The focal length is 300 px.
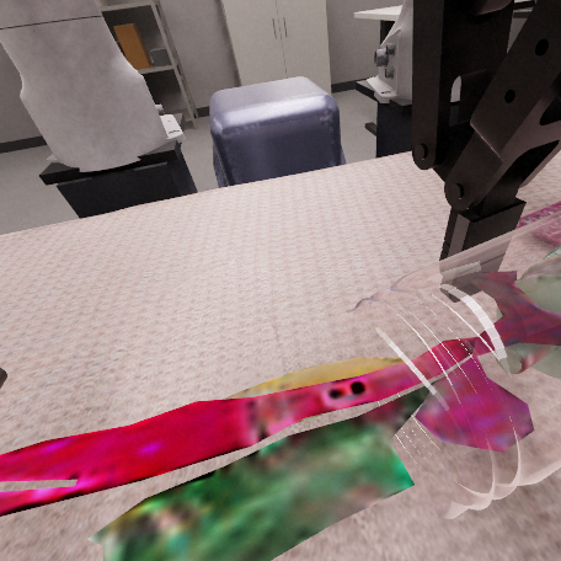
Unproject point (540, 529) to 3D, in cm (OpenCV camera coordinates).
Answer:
(9.2, 8.8, 9.0)

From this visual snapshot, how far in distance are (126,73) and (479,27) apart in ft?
1.495

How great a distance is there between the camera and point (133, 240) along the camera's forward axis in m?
0.299

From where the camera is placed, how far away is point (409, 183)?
28.9 centimetres

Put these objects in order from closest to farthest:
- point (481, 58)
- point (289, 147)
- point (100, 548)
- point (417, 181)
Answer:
point (481, 58) → point (100, 548) → point (417, 181) → point (289, 147)

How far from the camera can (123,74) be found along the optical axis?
0.419 m

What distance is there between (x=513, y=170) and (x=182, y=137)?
0.483 metres

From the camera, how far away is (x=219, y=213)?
310 mm

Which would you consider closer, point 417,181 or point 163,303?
point 163,303

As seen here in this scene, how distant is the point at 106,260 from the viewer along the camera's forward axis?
0.281 meters

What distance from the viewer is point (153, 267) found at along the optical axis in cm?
26.0

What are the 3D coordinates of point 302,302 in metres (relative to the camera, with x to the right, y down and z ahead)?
(0.017, 0.014, 0.198)

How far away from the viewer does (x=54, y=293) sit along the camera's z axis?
10.16 inches

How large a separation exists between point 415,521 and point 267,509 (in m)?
0.081

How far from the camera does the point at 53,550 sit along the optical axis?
0.411ft

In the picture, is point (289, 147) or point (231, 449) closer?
point (231, 449)

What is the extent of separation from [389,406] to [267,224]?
22.5 cm
